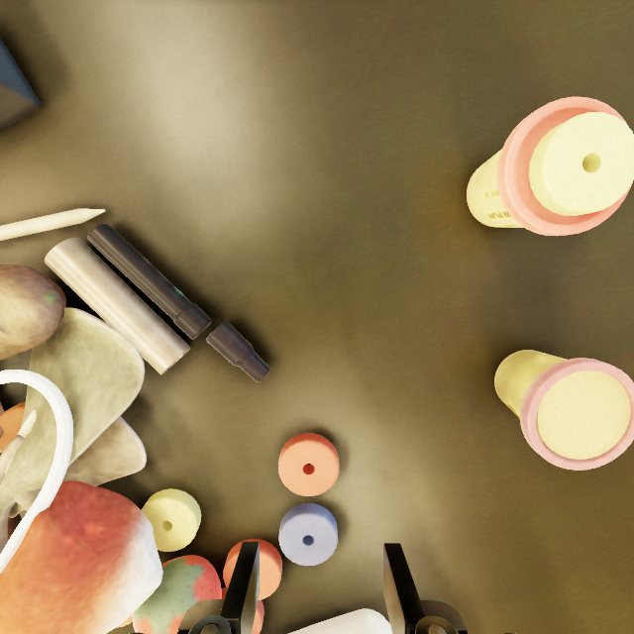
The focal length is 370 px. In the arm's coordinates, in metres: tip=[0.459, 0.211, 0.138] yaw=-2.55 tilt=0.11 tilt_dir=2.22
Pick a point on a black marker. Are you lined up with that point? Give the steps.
Black marker: at (150, 276)
Going straight down, the gripper lands at: (319, 465)
Gap right in the image: about -0.092 m
Gap up in the image: about 0.112 m
Image right, in the arm's axes = (cos(yaw), sin(yaw)) = (cos(-2.55), sin(-2.55)) = (-0.830, -0.558)
Image up, in the arm's axes = (-sin(yaw), cos(yaw)) = (0.558, -0.830)
Move = gap right * image right + gap up * image up = -0.092 * (-0.830, -0.558) + 0.112 * (0.558, -0.830) = (0.139, -0.042) m
New position = tip + move = (0.459, 0.211) + (0.139, -0.042) = (0.598, 0.169) m
Length of the move = sqrt(0.139^2 + (-0.042)^2) = 0.145 m
Lined up (within 0.02 m)? 0.145 >= 0.02, so no
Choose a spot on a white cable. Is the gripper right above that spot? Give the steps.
White cable: at (63, 444)
Going straight down, the gripper lands at: (319, 465)
Gap right in the image: about -0.129 m
Gap up in the image: about 0.031 m
Image right, in the arm's axes = (cos(yaw), sin(yaw)) = (cos(-2.55), sin(-2.55)) = (-0.830, -0.558)
Image up, in the arm's axes = (-sin(yaw), cos(yaw)) = (0.558, -0.830)
Move = gap right * image right + gap up * image up = -0.129 * (-0.830, -0.558) + 0.031 * (0.558, -0.830) = (0.124, 0.046) m
New position = tip + move = (0.459, 0.211) + (0.124, 0.046) = (0.583, 0.257) m
Length of the move = sqrt(0.124^2 + 0.046^2) = 0.132 m
Lined up (within 0.02 m)? 0.132 >= 0.02, so no
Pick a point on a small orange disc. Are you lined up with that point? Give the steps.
Small orange disc: at (290, 460)
Going straight down, the gripper lands at: (319, 465)
Gap right in the image: about -0.017 m
Gap up in the image: about 0.003 m
Image right, in the arm's axes = (cos(yaw), sin(yaw)) = (cos(-2.55), sin(-2.55)) = (-0.830, -0.558)
Image up, in the arm's axes = (-sin(yaw), cos(yaw)) = (0.558, -0.830)
Move = gap right * image right + gap up * image up = -0.017 * (-0.830, -0.558) + 0.003 * (0.558, -0.830) = (0.016, 0.007) m
New position = tip + move = (0.459, 0.211) + (0.016, 0.007) = (0.475, 0.218) m
Length of the move = sqrt(0.016^2 + 0.007^2) = 0.017 m
Lined up (within 0.02 m)? 0.017 < 0.02, so yes
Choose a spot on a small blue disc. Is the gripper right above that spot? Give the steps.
Small blue disc: at (310, 545)
Going straight down, the gripper lands at: (319, 465)
Gap right in the image: about -0.005 m
Gap up in the image: about -0.054 m
Image right, in the arm's axes = (cos(yaw), sin(yaw)) = (cos(-2.55), sin(-2.55)) = (-0.830, -0.558)
Image up, in the arm's axes = (-sin(yaw), cos(yaw)) = (0.558, -0.830)
Move = gap right * image right + gap up * image up = -0.005 * (-0.830, -0.558) + (-0.054) * (0.558, -0.830) = (-0.026, 0.048) m
New position = tip + move = (0.459, 0.211) + (-0.026, 0.048) = (0.433, 0.259) m
Length of the move = sqrt((-0.026)^2 + 0.048^2) = 0.055 m
Lined up (within 0.02 m)? 0.055 >= 0.02, so no
